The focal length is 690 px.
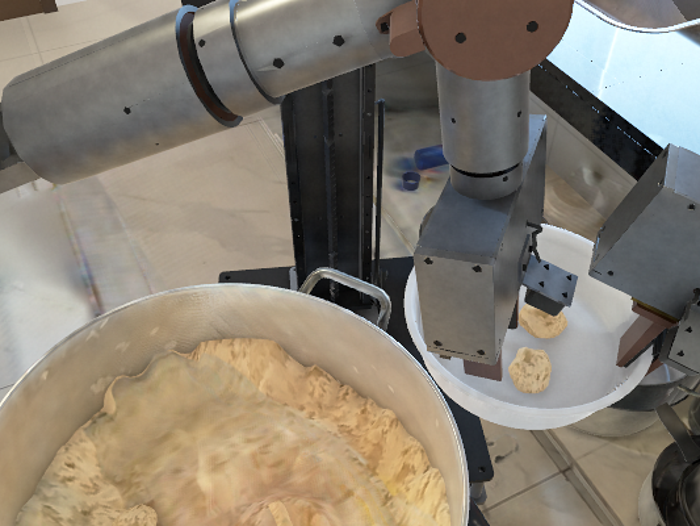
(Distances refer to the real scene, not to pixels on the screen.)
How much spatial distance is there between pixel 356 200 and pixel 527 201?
77.5 centimetres

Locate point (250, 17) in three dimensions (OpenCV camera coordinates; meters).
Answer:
(-0.042, -0.104, 0.294)

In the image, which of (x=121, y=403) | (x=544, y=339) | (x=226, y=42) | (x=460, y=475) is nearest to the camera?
(x=226, y=42)

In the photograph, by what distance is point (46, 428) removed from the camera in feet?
1.906

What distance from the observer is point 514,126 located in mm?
359

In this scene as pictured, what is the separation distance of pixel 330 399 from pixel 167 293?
18.4cm

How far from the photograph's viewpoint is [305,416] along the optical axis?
25.97 inches

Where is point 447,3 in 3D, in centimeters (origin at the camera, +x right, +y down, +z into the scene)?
(3.5, -9.3, 24.8)

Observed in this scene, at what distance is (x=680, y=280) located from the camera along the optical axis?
0.407m

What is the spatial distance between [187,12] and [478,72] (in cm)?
14.0

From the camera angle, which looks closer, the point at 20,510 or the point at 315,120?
the point at 20,510

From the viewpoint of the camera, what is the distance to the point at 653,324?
17.72 inches

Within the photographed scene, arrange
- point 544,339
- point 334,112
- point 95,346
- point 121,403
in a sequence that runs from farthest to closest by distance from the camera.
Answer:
point 334,112
point 121,403
point 95,346
point 544,339

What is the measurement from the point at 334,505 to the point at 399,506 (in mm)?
57

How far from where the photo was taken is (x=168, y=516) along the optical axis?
0.597 meters

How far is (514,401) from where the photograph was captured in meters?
0.500

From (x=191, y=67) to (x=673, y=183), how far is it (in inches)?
10.16

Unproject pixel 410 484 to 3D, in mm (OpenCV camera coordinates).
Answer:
(52, 190, 592)

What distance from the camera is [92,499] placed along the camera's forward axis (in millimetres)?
605

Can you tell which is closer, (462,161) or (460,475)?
(462,161)

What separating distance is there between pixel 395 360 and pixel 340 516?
0.146 metres

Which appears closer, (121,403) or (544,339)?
(544,339)

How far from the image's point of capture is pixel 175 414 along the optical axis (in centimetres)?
65.9
